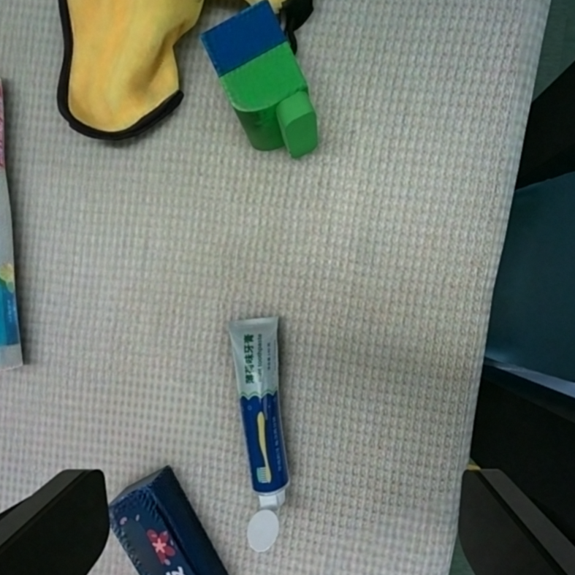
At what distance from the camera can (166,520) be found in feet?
0.897

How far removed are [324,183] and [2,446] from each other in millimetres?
468

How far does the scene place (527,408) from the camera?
35.8cm

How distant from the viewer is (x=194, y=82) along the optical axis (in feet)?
1.098

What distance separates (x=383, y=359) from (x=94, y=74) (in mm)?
427

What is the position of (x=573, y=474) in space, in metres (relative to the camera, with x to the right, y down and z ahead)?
(0.310, 0.203, 0.273)

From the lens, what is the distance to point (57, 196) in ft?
1.147

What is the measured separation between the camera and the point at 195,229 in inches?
12.85

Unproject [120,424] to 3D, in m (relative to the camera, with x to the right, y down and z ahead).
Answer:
(-0.184, 0.156, 0.326)

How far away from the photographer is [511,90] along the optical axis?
0.926 ft

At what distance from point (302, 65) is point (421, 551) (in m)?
0.518

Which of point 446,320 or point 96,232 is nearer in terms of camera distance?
point 446,320

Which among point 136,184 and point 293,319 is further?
point 136,184

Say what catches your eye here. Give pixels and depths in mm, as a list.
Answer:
- blue green block (234, 44): 261 mm
- toothpaste tube (261, 337): 288 mm

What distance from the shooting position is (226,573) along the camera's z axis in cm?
29.5

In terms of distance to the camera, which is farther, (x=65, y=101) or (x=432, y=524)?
(x=65, y=101)

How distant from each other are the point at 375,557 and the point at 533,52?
528 millimetres

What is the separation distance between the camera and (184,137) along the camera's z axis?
33.3 cm
